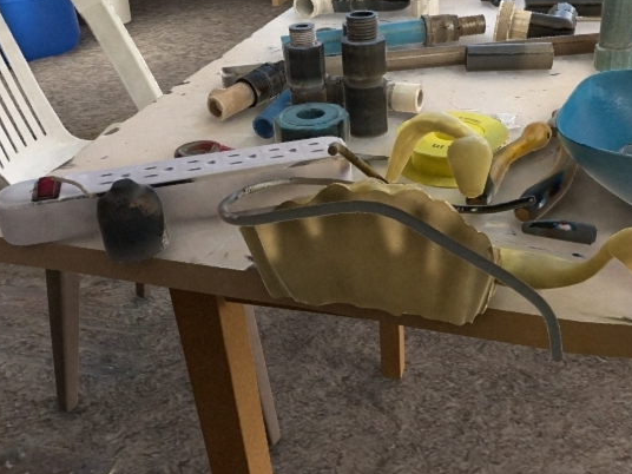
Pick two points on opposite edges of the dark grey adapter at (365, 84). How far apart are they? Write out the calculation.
True span ≈ 10.3 cm
Opposite edges: (361, 10), (368, 138)
Span in the image = √((368 − 361)² + (138 − 10)²) = 128 px
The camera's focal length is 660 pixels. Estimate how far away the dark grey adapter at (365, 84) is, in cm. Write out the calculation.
Depth = focal length × true span ÷ span in the image = 660 × 10.3 ÷ 128 = 53.1 cm
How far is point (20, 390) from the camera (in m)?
1.287
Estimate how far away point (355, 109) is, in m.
0.544
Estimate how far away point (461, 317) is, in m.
0.337
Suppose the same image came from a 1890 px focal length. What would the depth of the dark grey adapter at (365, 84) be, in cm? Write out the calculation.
Depth = focal length × true span ÷ span in the image = 1890 × 10.3 ÷ 128 = 152.1 cm
